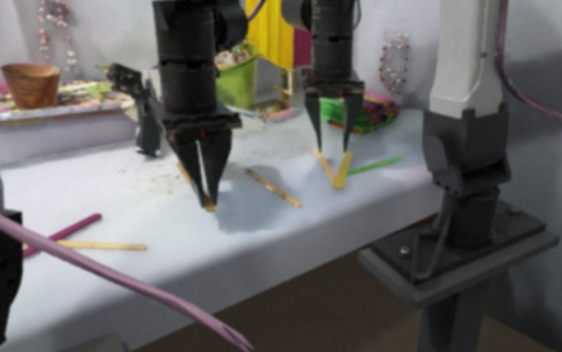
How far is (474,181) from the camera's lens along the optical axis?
491 millimetres

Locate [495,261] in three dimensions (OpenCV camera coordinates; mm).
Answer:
(235, 92, 499)

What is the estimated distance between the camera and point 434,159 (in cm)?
48.8

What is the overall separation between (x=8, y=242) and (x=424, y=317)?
1.452 ft

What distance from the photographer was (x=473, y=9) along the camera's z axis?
0.432 m

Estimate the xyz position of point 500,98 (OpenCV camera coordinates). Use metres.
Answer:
(0.229, -0.080, 0.475)

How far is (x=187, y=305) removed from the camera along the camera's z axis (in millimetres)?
268

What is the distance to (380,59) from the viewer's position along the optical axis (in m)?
0.911

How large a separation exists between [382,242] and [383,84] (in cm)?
47.8

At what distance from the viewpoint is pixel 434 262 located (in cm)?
46.0

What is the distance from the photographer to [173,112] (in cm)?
55.3

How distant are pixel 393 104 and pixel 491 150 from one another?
0.453 m

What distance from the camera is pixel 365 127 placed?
859mm

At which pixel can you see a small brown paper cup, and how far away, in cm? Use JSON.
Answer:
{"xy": [41, 78], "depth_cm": 75.1}

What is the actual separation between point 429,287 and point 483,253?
0.287ft
